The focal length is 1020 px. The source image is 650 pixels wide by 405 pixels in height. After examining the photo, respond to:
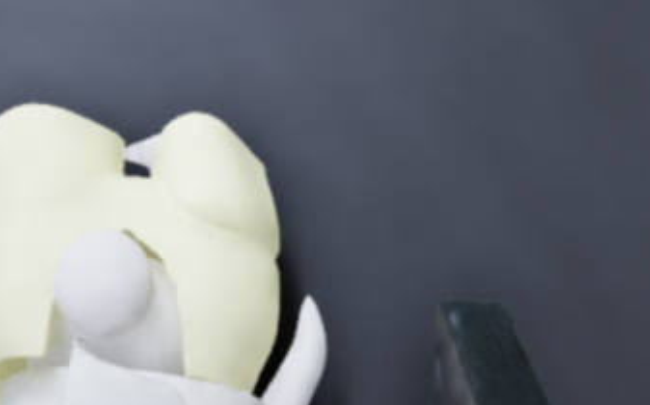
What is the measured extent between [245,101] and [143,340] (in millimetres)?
54

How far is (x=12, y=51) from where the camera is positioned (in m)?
0.152

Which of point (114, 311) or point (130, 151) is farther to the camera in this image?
point (130, 151)

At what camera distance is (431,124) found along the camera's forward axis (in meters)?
0.155

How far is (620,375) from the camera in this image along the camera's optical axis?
143mm

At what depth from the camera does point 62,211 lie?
11.4 centimetres

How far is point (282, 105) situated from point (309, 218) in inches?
0.73

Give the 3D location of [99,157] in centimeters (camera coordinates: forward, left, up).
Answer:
(12.2, 2.8, 0.6)

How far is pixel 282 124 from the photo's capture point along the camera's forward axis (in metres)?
0.152

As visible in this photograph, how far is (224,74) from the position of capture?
0.154 metres

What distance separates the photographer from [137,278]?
10.6 centimetres

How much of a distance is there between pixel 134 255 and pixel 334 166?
50 millimetres

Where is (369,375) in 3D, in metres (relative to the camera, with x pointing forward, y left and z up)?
(0.139, -0.006, -0.023)

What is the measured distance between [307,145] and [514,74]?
0.034m

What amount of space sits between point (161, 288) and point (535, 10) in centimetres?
8.3

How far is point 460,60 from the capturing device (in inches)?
6.27

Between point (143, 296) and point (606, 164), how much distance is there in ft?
0.258

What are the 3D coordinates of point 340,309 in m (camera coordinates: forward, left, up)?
(0.142, -0.002, -0.015)

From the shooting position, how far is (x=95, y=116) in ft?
0.491
